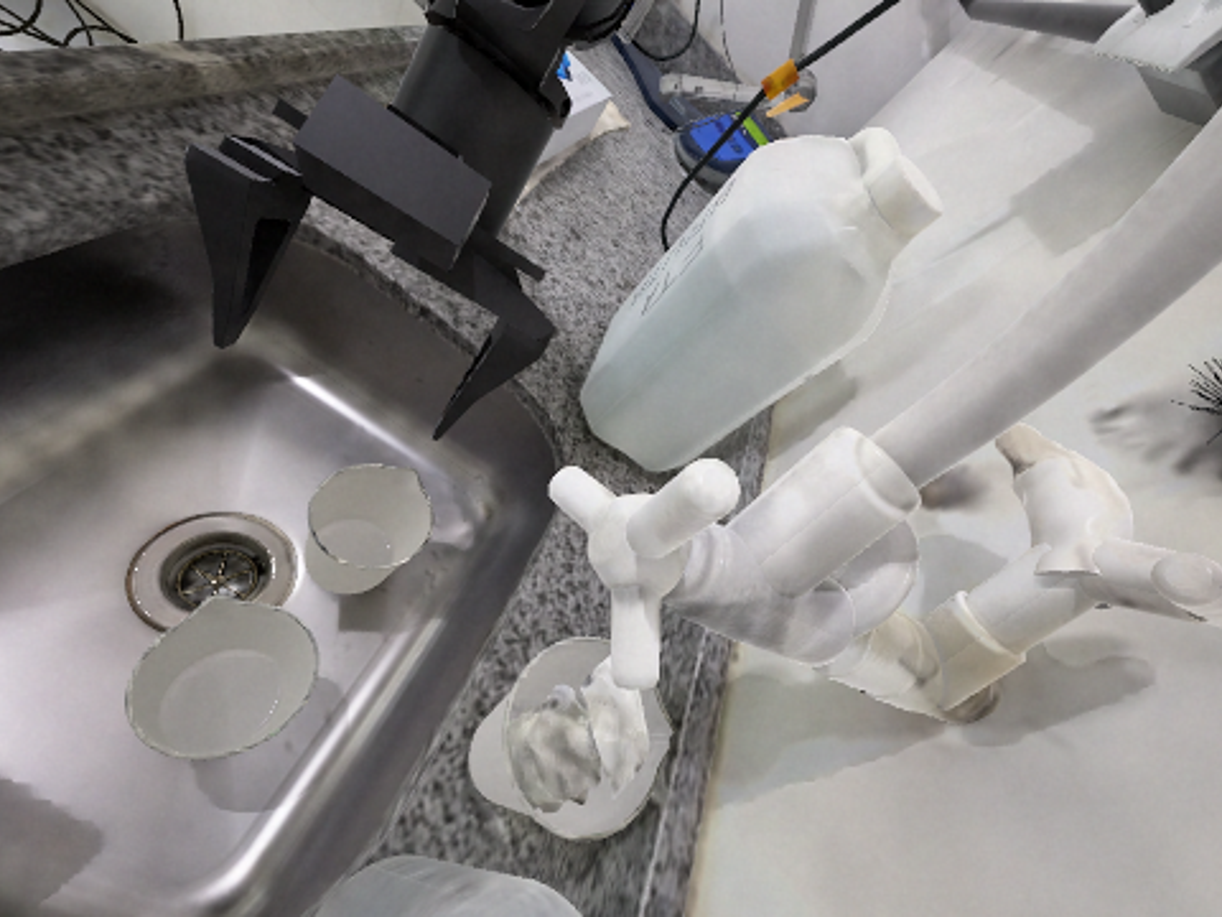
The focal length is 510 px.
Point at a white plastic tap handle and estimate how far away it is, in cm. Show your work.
Location: (640, 566)
Edges: (645, 494), (656, 684)
Size in pixels = sqrt((656 - 645)^2 + (684 - 494)^2) = 190 px
Real size ≈ 4.1 cm
Depth = focal length * real size / size in pixels = 510 * 4.1 / 190 = 11.0 cm
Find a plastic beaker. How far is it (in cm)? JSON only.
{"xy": [179, 711], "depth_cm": 32.2}
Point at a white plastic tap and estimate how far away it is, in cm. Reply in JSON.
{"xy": [849, 569], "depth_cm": 15.1}
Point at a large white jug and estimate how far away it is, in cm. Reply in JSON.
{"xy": [821, 266], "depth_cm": 29.8}
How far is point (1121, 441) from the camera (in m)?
0.197
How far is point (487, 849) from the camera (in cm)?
26.0
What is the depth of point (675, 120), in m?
0.925
